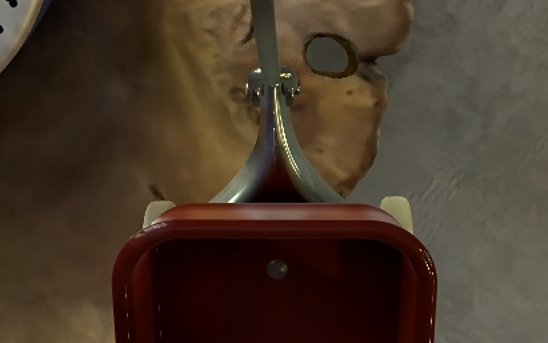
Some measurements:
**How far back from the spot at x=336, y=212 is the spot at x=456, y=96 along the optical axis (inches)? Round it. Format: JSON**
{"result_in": 5}

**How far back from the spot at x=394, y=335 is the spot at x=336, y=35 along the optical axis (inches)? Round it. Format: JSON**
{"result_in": 2}

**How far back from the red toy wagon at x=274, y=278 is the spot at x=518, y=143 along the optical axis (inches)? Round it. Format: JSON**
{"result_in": 4}

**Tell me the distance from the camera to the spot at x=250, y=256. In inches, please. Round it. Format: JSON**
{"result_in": 6}

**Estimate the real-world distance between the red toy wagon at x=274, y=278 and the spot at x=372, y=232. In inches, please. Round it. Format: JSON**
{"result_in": 1}

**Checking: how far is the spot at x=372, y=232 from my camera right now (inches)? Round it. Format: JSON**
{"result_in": 5}

